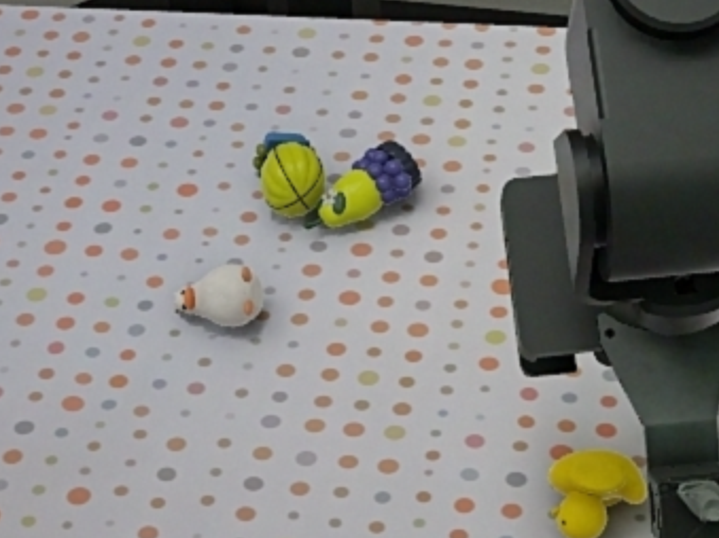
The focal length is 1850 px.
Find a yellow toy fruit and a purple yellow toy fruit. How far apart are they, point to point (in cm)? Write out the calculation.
Yellow toy fruit: pixel (281, 157), depth ≈ 86.8 cm
Purple yellow toy fruit: pixel (382, 176), depth ≈ 86.8 cm
Gap in the image plane ≈ 4.8 cm
Depth gap = 86.8 − 86.8 = 0.0 cm
Total distance = √(gap in the image plane² + depth gap²) = √(4.8² + 0.0²) = 4.8 cm
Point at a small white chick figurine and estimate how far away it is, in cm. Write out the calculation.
Pixel: (232, 284)
Opposite edges: (174, 295), (262, 295)
Size in the image = 262 − 174 = 88 px
Actual size ≈ 4.1 cm
Distance = focal length × actual size ÷ size in the image = 1850 × 4.1 ÷ 88 = 86.2 cm
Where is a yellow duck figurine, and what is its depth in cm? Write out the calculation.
Pixel: (611, 479)
Opposite edges: (555, 516), (629, 457)
Size in the image = √((629 − 555)² + (516 − 457)²) = 95 px
Actual size ≈ 3.8 cm
Distance = focal length × actual size ÷ size in the image = 1850 × 3.8 ÷ 95 = 74.0 cm
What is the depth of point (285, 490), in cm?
76.8
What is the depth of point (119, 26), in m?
1.00
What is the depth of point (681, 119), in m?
0.56
